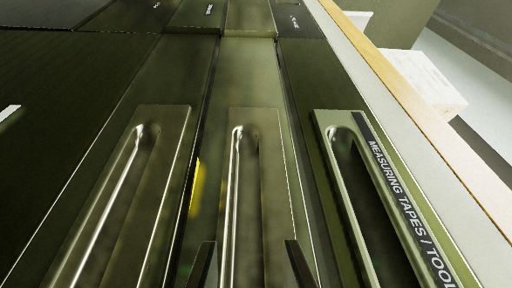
**Question:** Is point [197, 178] left or right of the gripper, and by how much?
**Answer:** 4.0 cm to the left

**Question:** What is the two-direction offset between the gripper axis and point [354, 183]?
**Answer:** 8.9 cm to the right, 0.8 cm up

**Question:** How do I get my jaws over to point [201, 50]? Need all three directions.
**Answer:** 6.9 cm to the left, 15.8 cm up, 22.5 cm forward

